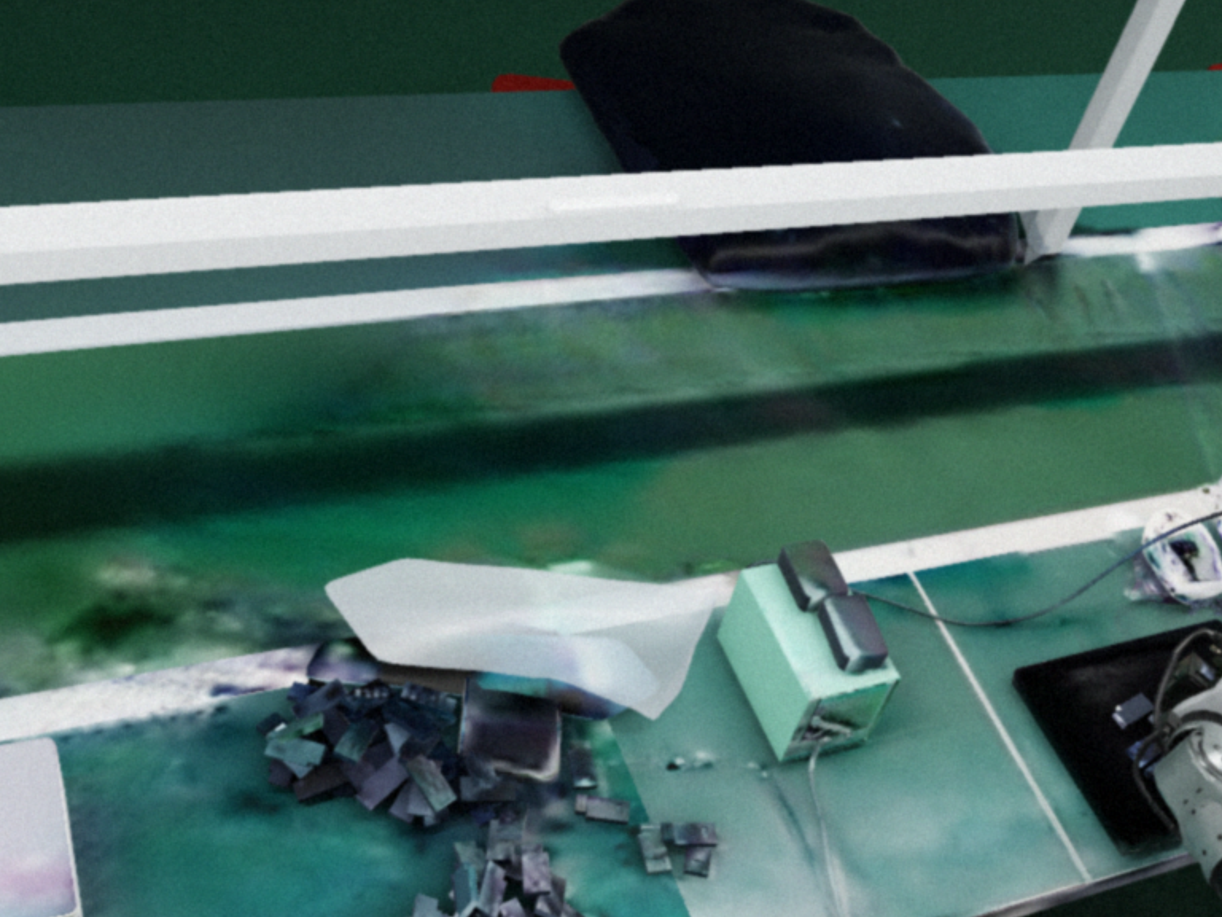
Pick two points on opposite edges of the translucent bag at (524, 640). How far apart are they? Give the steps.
True span ≈ 27.1 cm
Edges: (347, 621), (690, 659)
Span in pixels = √((690 - 347)² + (659 - 621)²) = 345 px
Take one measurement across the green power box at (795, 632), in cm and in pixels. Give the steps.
True span ≈ 16.4 cm
Edges: (762, 565), (852, 744)
Span in pixels = √((852 - 762)² + (744 - 565)²) = 200 px
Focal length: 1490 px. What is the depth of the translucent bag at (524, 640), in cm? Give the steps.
Depth = focal length · true span / span in pixels = 1490 · 27.1 / 345 = 117.0 cm
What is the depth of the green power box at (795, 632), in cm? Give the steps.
Depth = focal length · true span / span in pixels = 1490 · 16.4 / 200 = 122.2 cm
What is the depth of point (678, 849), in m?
1.140
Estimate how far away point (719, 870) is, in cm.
113.7
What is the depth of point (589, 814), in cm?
113.5
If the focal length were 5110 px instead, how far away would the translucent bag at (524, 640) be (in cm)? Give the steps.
Depth = focal length · true span / span in pixels = 5110 · 27.1 / 345 = 401.4 cm
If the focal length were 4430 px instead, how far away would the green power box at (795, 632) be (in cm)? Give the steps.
Depth = focal length · true span / span in pixels = 4430 · 16.4 / 200 = 363.3 cm
